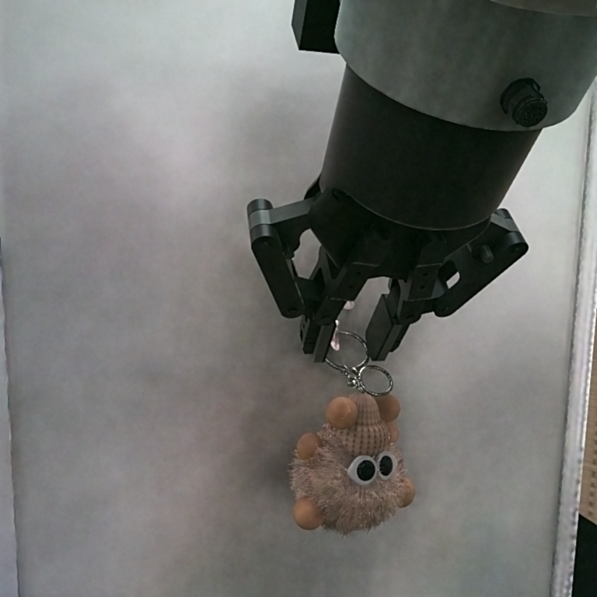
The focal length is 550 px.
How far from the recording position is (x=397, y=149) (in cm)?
18.6

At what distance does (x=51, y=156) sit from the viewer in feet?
0.95

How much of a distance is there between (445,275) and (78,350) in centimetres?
20.6

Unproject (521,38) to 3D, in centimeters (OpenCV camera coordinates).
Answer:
(5.9, -6.9, 14.6)

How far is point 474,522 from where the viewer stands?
1.255ft

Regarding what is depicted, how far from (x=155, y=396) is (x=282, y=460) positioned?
0.09m

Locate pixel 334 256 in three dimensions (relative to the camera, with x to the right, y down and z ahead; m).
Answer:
(0.016, -0.019, 0.249)

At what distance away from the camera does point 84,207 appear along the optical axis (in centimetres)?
29.8

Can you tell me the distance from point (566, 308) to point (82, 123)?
323 millimetres

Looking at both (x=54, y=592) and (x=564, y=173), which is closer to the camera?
(x=54, y=592)

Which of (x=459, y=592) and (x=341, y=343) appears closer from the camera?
(x=341, y=343)

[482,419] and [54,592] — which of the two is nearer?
[54,592]

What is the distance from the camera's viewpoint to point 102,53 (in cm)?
29.0

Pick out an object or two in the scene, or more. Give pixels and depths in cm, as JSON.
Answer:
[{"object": "plush keychain", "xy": [355, 460], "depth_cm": 28.6}]

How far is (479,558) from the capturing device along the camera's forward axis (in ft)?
1.27

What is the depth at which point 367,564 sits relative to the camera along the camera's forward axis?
36.8cm

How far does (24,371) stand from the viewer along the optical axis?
302 millimetres

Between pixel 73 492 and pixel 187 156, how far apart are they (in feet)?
0.66
